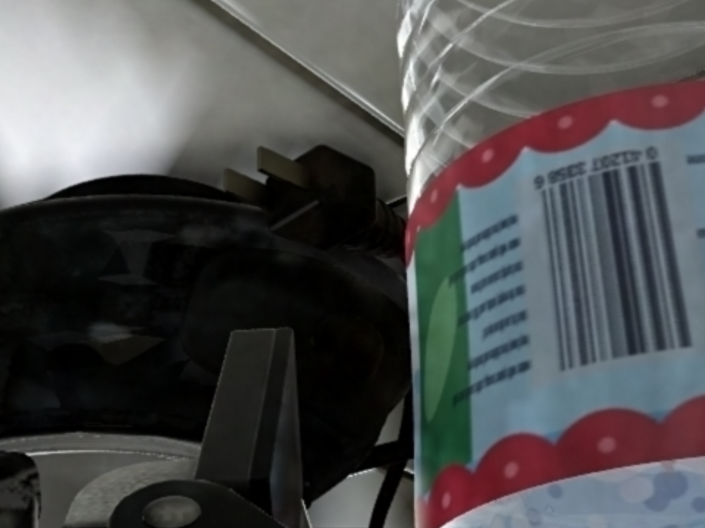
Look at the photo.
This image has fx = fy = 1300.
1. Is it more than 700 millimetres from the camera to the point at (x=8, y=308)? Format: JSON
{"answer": false}
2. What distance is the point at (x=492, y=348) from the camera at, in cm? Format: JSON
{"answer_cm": 13.4}
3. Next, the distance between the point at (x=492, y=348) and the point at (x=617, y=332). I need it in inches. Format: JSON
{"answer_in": 0.6}
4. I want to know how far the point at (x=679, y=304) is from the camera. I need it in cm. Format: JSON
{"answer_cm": 12.5}
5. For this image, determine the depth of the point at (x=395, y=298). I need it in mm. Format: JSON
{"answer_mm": 350}
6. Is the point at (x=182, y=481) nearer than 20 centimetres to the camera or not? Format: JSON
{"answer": true}
